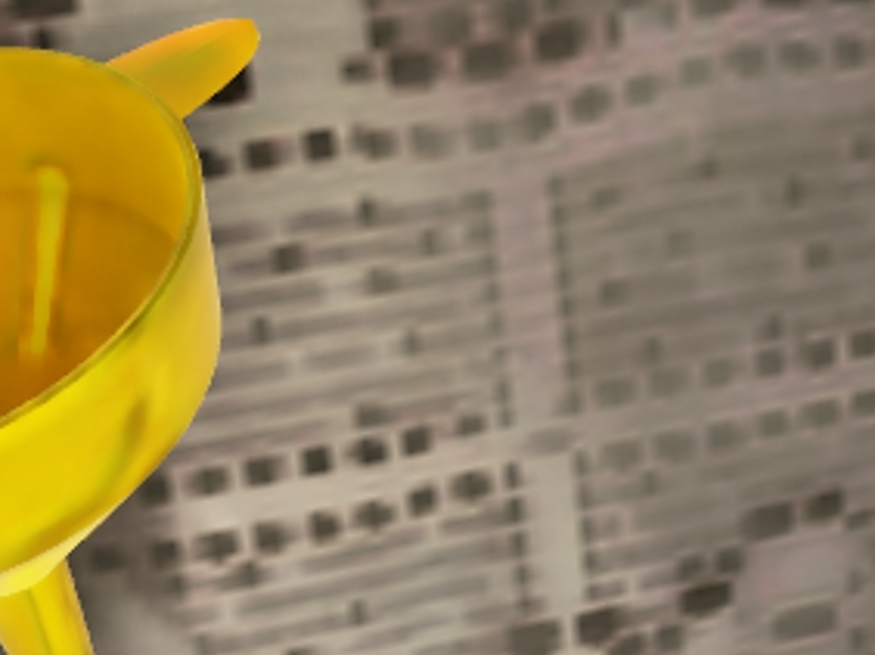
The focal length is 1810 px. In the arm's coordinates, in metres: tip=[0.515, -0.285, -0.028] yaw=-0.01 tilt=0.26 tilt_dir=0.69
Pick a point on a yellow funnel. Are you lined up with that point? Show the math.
Yellow funnel: pixel (17, 296)
Spot straight below the gripper: (104, 136)
Offset right in the picture ≈ -0.008 m
Offset up in the picture ≈ -0.015 m
Picture right, in the arm's axes = (cos(yaw), sin(yaw)) = (cos(-0.01), sin(-0.01)) = (1.000, -0.010)
Picture up, in the arm's axes = (-sin(yaw), cos(yaw)) = (0.010, 1.000)
Move = offset right × picture right + offset up × picture up = -0.008 × (1.000, -0.010) + (-0.015) × (0.010, 1.000) = (-0.008, -0.015) m
Target = tip + move = (0.515, -0.285) + (-0.008, -0.015) = (0.507, -0.300) m
Distance to move = √((-0.008)² + (-0.015)²) = 0.017 m
Lined up (within 0.02 m)? 0.017 < 0.02, so yes
